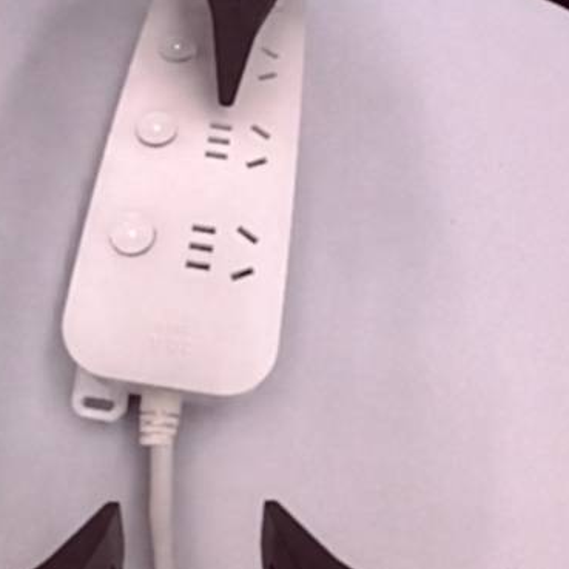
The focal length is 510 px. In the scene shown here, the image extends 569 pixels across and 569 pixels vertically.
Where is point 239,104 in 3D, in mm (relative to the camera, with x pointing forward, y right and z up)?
(182, -15, 68)

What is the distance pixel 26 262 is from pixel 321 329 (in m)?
0.12

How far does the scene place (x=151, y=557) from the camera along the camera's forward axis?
15.3cm

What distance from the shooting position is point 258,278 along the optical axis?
0.528 ft

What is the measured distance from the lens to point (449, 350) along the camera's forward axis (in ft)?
0.66

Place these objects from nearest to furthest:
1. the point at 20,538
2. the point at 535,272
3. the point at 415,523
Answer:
the point at 20,538
the point at 415,523
the point at 535,272

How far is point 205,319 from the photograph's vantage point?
15.3 centimetres

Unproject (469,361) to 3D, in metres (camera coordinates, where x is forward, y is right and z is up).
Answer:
(0.201, 0.077, -0.030)

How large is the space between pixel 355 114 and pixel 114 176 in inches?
4.74

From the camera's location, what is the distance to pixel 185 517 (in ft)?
0.53

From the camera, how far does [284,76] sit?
0.19 m

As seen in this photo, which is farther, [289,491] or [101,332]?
[289,491]

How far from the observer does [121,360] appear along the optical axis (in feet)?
0.47

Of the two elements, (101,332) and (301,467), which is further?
(301,467)

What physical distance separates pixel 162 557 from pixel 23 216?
0.457 feet

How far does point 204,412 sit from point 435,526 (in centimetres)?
10.0

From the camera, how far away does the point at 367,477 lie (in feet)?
0.58
